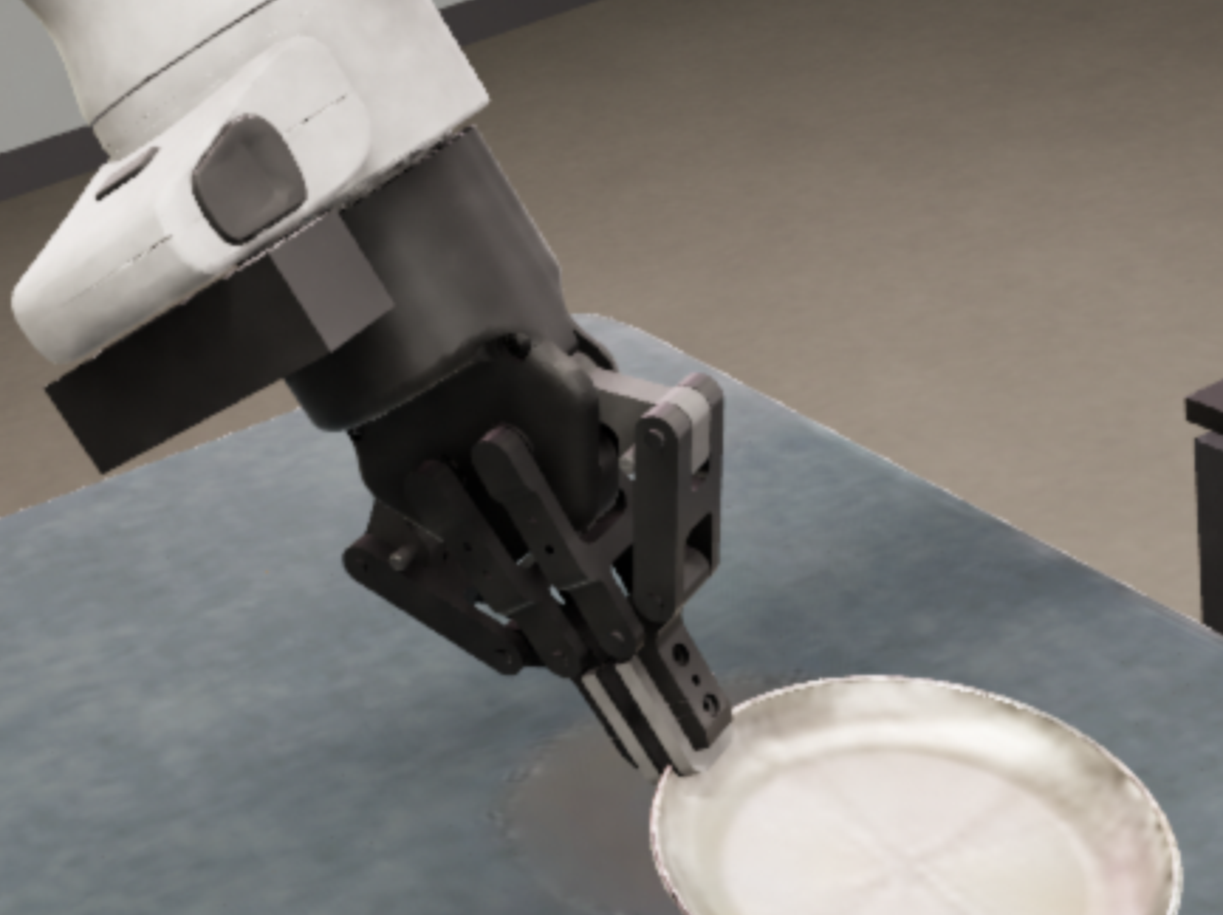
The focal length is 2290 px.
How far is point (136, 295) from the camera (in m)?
0.504
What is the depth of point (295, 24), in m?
0.524
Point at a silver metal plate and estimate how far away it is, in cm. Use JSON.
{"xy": [896, 896], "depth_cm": 58.3}
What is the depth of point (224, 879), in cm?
80.2
